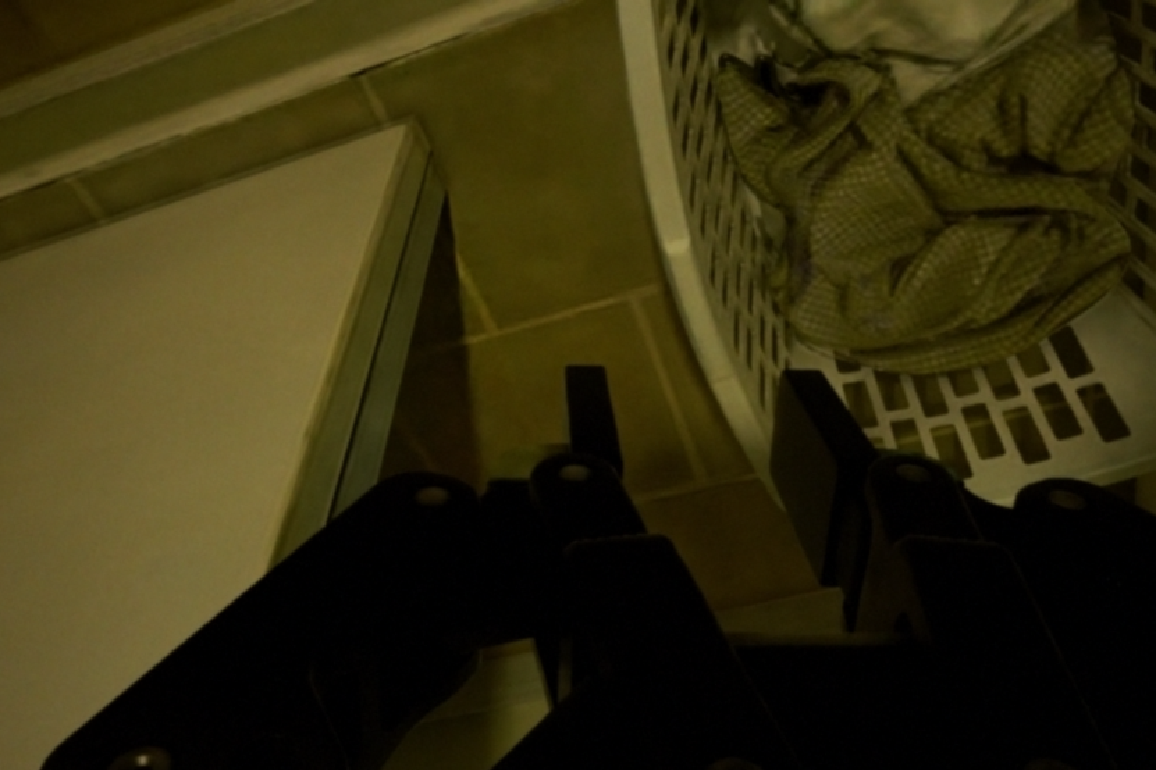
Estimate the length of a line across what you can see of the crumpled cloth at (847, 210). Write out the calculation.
True size ~ 34.2 cm
Edge pixels: (731, 145), (1058, 330)
Size in the image = sqrt((1058 - 731)**2 + (330 - 145)**2) = 376 px
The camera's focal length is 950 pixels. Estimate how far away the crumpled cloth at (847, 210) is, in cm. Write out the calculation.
Distance from the camera = focal length * true size / size in the image = 950 * 34.2 / 376 = 86.4 cm
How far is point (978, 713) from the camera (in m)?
0.080
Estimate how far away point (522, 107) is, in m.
0.848
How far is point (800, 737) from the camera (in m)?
0.085
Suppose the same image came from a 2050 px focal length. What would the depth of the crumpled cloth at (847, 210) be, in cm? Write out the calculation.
Distance from the camera = focal length * true size / size in the image = 2050 * 34.2 / 376 = 186.5 cm
